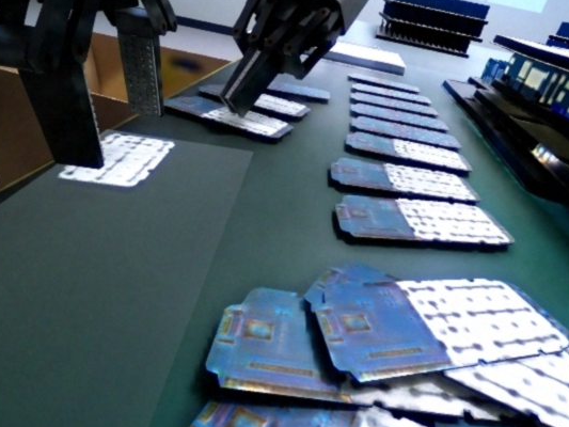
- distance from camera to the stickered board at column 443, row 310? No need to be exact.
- Approx. 14 centimeters
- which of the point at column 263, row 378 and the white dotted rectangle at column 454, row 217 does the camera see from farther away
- The white dotted rectangle at column 454, row 217
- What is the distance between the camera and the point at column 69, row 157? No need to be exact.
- Approx. 19 centimeters
